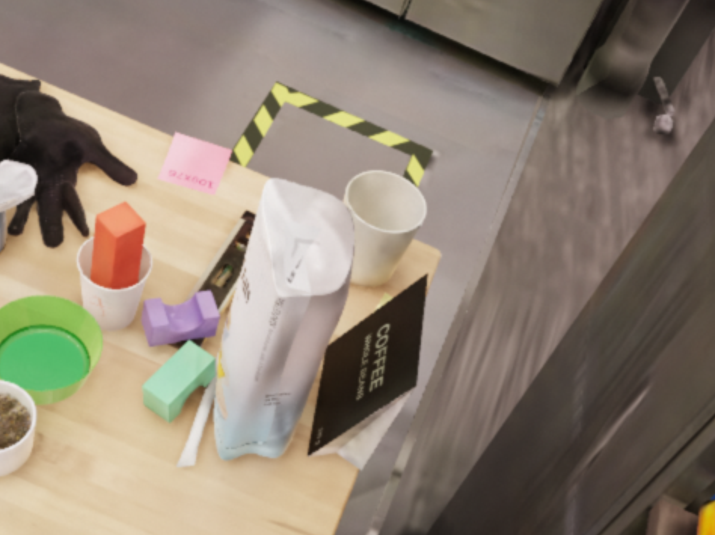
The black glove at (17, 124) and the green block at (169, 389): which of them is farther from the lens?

The black glove.

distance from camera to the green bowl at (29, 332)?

114.2 centimeters.

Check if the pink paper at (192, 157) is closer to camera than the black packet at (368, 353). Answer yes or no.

No.

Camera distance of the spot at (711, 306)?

107.1 centimeters.

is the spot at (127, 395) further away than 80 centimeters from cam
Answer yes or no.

Yes.

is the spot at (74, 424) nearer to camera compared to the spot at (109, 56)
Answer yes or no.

Yes.

